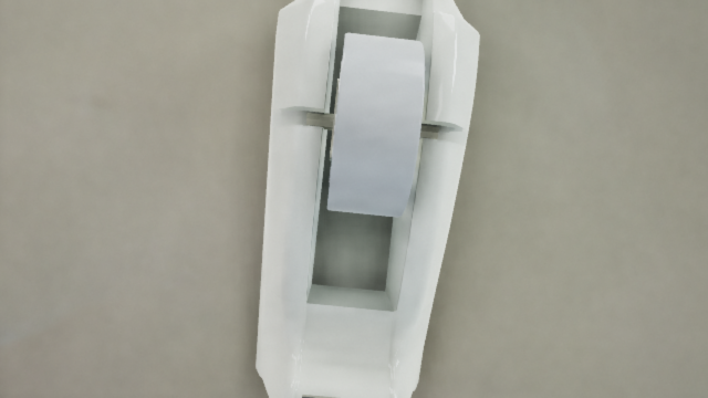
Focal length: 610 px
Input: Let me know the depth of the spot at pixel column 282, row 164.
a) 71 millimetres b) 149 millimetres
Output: b
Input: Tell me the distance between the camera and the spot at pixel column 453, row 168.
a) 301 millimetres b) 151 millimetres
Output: b
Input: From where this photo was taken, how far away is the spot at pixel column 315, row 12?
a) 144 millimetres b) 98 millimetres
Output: a
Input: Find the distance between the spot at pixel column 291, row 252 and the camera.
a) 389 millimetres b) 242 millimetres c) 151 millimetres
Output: c
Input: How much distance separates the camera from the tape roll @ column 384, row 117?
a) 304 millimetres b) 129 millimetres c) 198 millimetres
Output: b
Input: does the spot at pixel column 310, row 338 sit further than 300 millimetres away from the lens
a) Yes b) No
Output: b
